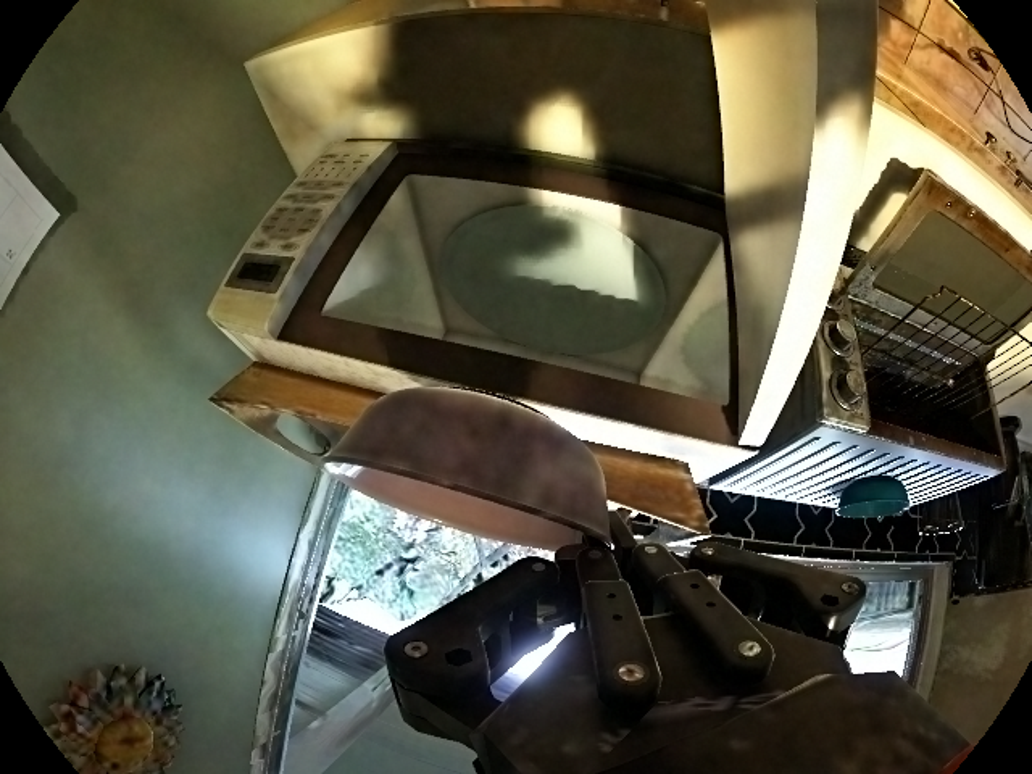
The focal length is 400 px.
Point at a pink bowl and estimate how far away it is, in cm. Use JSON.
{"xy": [455, 434], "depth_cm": 11.0}
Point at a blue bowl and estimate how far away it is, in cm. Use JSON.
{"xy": [882, 497], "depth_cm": 33.6}
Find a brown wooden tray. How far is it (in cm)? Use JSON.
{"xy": [307, 392], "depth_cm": 35.5}
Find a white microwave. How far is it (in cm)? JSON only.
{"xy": [576, 276], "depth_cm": 50.7}
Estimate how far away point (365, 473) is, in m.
0.171
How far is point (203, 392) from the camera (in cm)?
43.6
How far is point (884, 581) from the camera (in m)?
0.610
